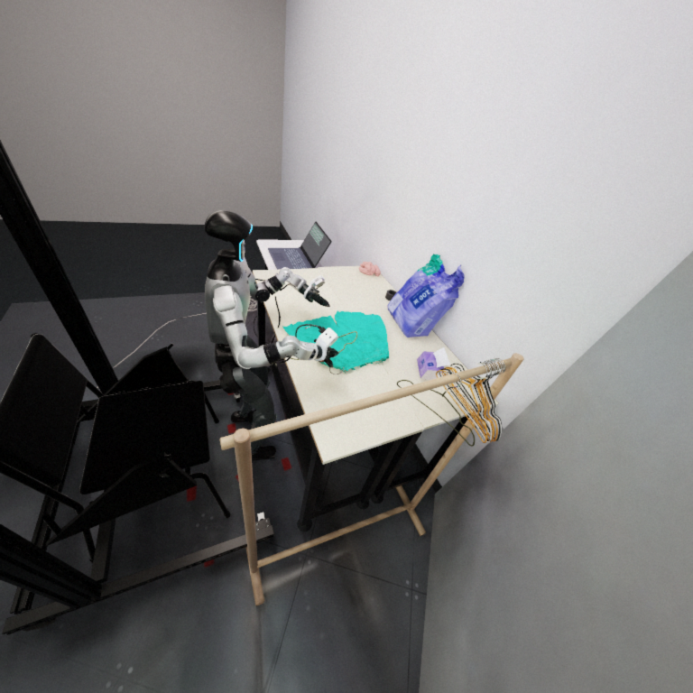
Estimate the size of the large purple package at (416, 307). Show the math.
Actual size ≈ 33.0 cm
Endpoints: (400, 328), (446, 273)
Size in pixels = √((446 − 400)² + (328 − 273)²) = 72 px
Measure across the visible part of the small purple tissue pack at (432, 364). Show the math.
Actual size ≈ 13.3 cm
Endpoints: (417, 367), (449, 361)
Size in pixels = √((449 − 417)² + (367 − 361)²) = 33 px
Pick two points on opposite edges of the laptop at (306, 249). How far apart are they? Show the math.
Actual size ≈ 42.9 cm
Endpoints: (275, 267), (328, 237)
Size in pixels = √((328 − 275)² + (267 − 237)²) = 61 px
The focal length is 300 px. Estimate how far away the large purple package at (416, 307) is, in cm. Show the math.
Distance from the camera = focal length × actual size ÷ size in pixels = 300 × 33.0 ÷ 72 = 137.5 cm
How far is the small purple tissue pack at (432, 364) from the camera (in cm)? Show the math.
Distance from the camera = focal length × actual size ÷ size in pixels = 300 × 13.3 ÷ 33 = 120.9 cm
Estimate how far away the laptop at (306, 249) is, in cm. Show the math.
Distance from the camera = focal length × actual size ÷ size in pixels = 300 × 42.9 ÷ 61 = 211.0 cm
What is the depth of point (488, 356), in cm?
125.2
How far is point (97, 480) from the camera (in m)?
1.049
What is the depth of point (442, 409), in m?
1.154
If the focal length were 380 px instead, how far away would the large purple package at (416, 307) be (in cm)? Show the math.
Distance from the camera = focal length × actual size ÷ size in pixels = 380 × 33.0 ÷ 72 = 174.2 cm
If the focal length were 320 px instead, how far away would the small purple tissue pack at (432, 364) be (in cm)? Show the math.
Distance from the camera = focal length × actual size ÷ size in pixels = 320 × 13.3 ÷ 33 = 129.0 cm
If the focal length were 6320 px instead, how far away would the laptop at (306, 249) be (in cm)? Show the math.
Distance from the camera = focal length × actual size ÷ size in pixels = 6320 × 42.9 ÷ 61 = 4444.7 cm
